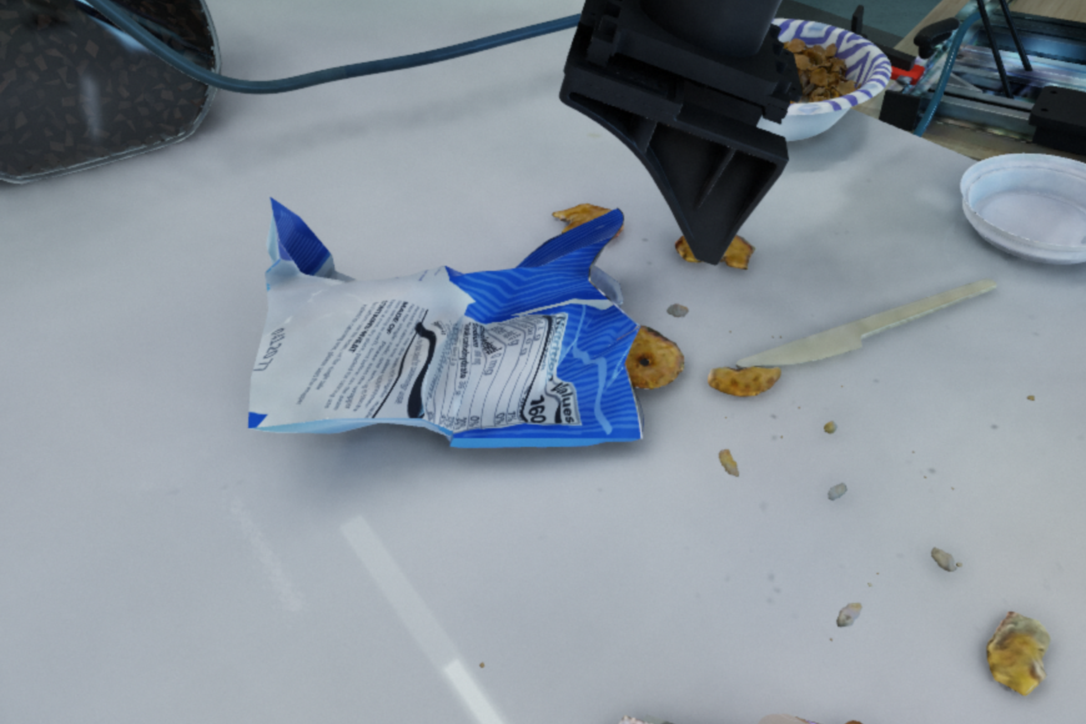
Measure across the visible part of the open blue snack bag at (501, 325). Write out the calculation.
Physical span ≈ 15.3 cm
Endpoints: (265, 319), (639, 330)
Apparent span = √((639 - 265)² + (330 - 319)²) = 374 px
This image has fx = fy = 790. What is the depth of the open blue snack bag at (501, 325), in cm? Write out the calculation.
Depth = focal length · physical span / apparent span = 790 · 15.3 / 374 = 32.3 cm
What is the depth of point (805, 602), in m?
0.283
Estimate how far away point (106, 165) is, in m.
0.527
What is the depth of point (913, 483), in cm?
32.0
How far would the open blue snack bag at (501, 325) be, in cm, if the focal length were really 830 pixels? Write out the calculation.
Depth = focal length · physical span / apparent span = 830 · 15.3 / 374 = 34.0 cm
